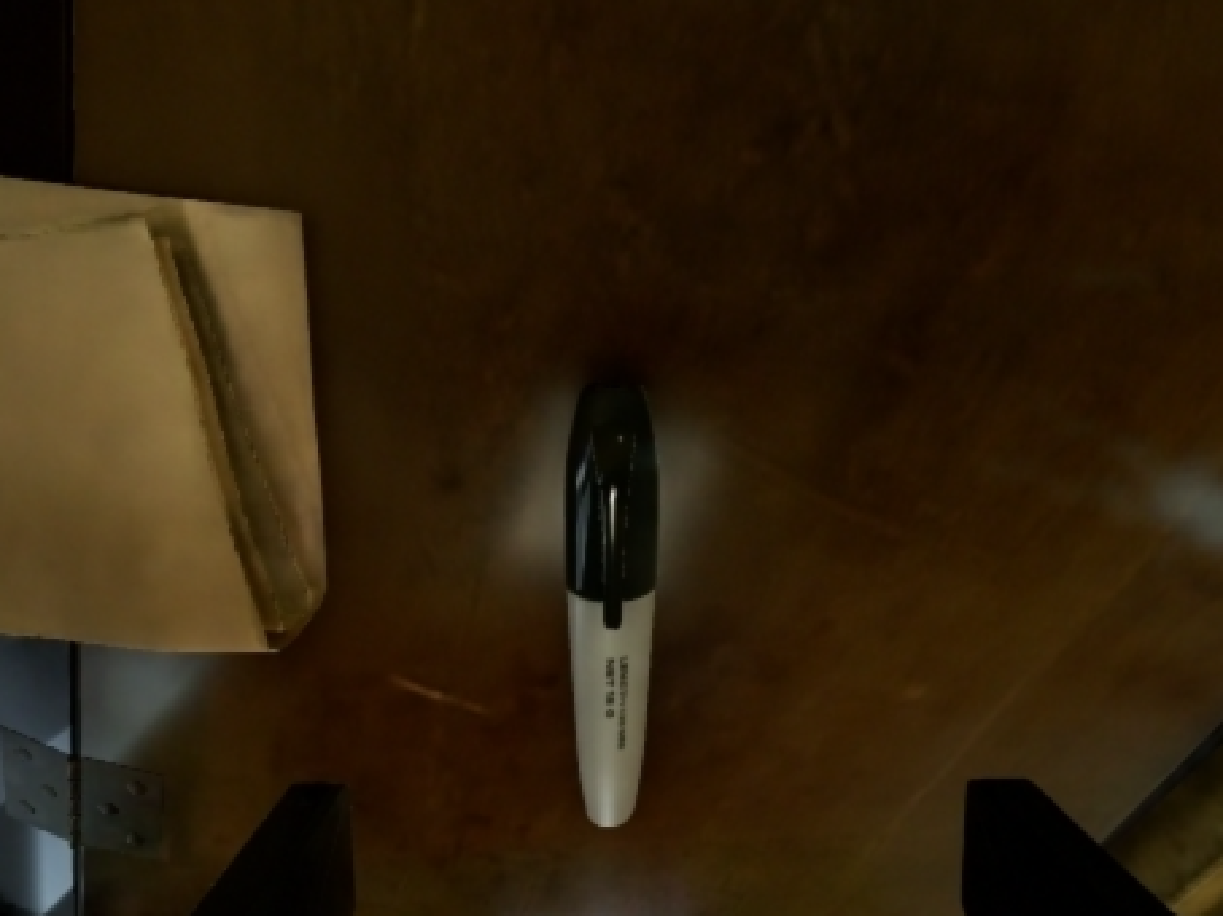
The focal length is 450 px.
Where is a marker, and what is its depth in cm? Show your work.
Position in the image: (618, 750)
Endpoints: (574, 708), (645, 708)
Span in the image = 645 - 574 = 71 px
True span ~ 1.9 cm
Depth = focal length * true span / span in the image = 450 * 1.9 / 71 = 12.0 cm
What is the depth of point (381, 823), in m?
0.152
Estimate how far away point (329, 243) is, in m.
0.098
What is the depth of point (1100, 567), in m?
0.121
